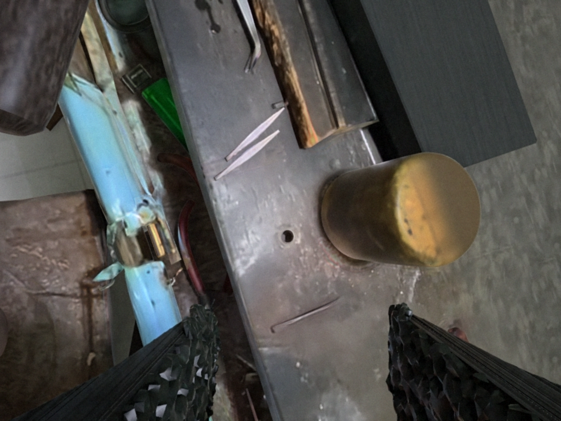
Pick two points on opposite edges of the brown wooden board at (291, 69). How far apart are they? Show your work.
Actual span ≈ 2.7 cm
Edges: (274, 75), (316, 61)
Span in pixels = √((316 − 274)² + (75 − 61)²) = 44 px
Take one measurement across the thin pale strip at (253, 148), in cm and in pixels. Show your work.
Actual span ≈ 5.1 cm
Edges: (215, 180), (278, 129)
Span in pixels = √((278 − 215)² + (180 − 129)²) = 81 px
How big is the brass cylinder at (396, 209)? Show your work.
Actual span ≈ 8.6 cm
Edges: (321, 209), (480, 209)
Span in pixels = 480 − 321 = 159 px
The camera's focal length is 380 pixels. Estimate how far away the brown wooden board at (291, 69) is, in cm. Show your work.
Distance from the camera = focal length × actual span ÷ span in pixels = 380 × 2.7 ÷ 44 = 23.3 cm
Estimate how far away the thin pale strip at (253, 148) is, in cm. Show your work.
Distance from the camera = focal length × actual span ÷ span in pixels = 380 × 5.1 ÷ 81 = 23.9 cm
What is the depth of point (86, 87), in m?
0.23
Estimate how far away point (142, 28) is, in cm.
28.9
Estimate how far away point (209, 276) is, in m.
0.29
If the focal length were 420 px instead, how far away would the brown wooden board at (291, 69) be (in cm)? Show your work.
Distance from the camera = focal length × actual span ÷ span in pixels = 420 × 2.7 ÷ 44 = 25.8 cm
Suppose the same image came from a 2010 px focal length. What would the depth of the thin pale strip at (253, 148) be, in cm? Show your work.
Distance from the camera = focal length × actual span ÷ span in pixels = 2010 × 5.1 ÷ 81 = 126.6 cm
